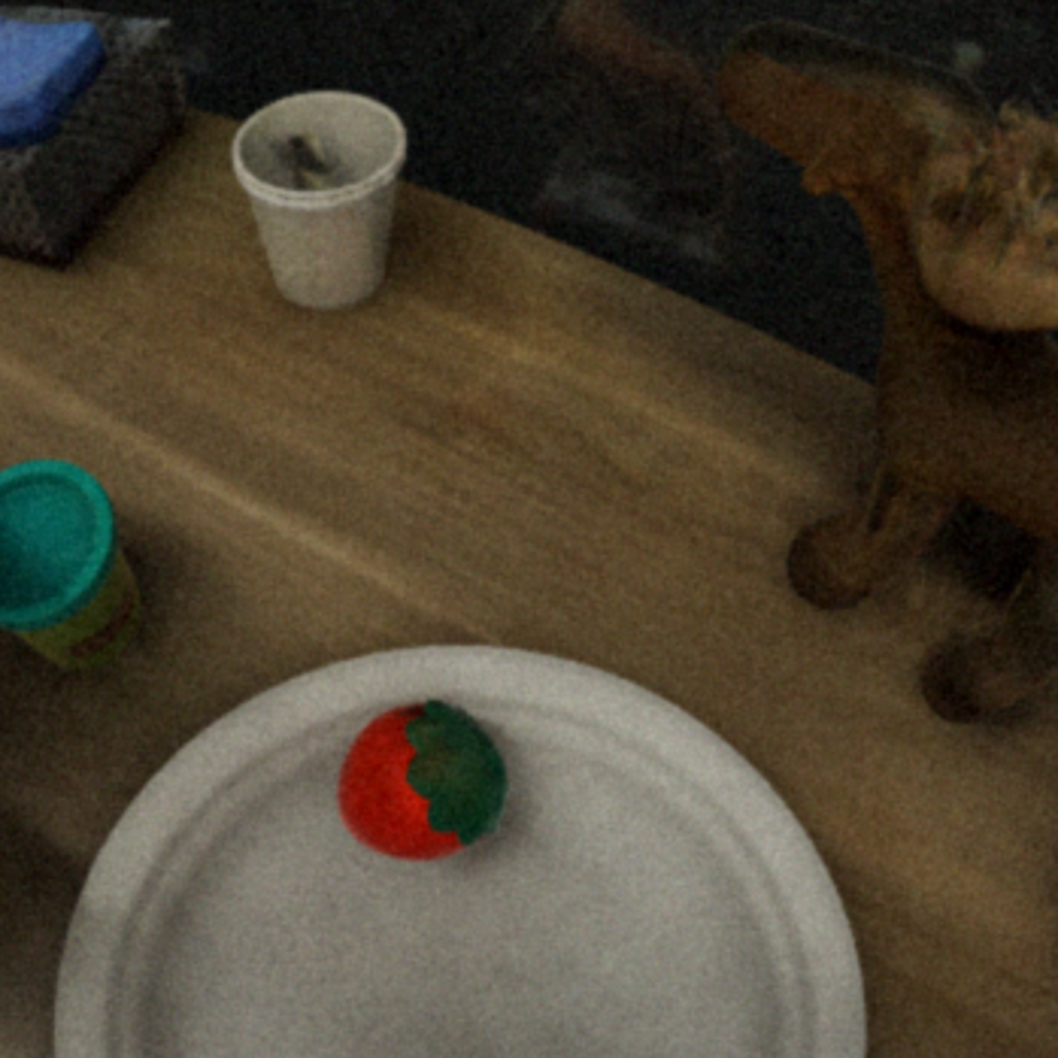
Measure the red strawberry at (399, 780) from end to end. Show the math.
True size ≈ 4.4 cm
Endpoints: (337, 780), (508, 780)
Apparent size = 508 - 337 = 171 px
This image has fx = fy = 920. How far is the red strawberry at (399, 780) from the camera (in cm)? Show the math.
Distance from the camera = focal length × true size / apparent size = 920 × 4.4 / 171 = 23.7 cm
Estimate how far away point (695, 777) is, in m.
0.247
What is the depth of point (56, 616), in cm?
22.6
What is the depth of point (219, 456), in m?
0.313
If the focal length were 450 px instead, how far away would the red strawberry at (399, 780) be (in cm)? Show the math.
Distance from the camera = focal length × true size / apparent size = 450 × 4.4 / 171 = 11.6 cm
